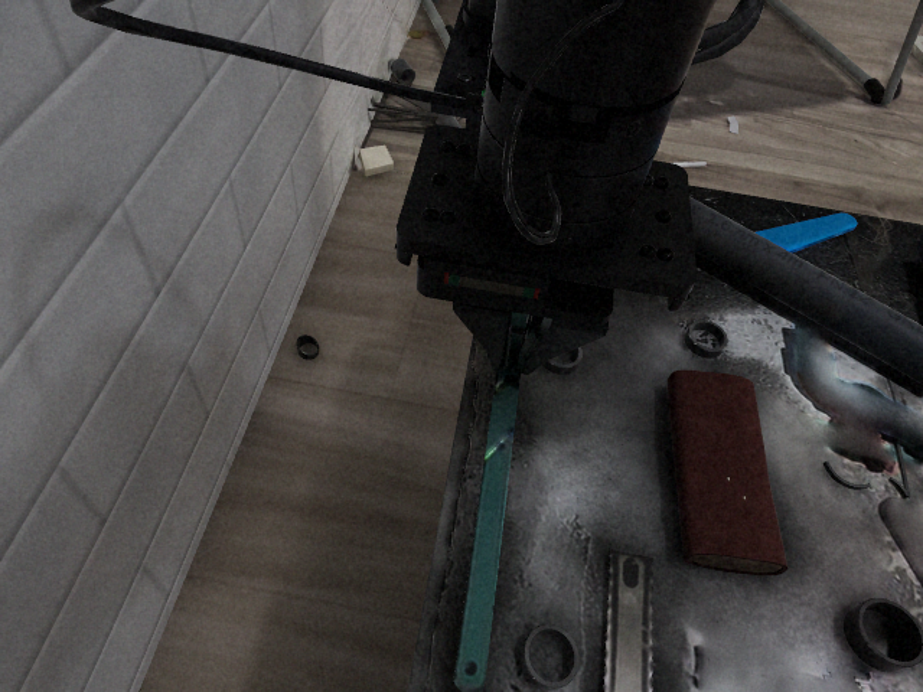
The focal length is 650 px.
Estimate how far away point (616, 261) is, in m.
0.217
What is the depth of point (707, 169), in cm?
90.7
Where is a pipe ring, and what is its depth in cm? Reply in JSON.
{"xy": [573, 645], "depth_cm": 25.0}
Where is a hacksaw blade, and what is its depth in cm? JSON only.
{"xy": [636, 574], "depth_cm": 27.3}
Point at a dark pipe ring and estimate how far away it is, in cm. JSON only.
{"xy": [879, 661], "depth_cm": 25.6}
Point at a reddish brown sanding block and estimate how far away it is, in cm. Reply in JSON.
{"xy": [737, 511], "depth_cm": 27.7}
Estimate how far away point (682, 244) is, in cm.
22.5
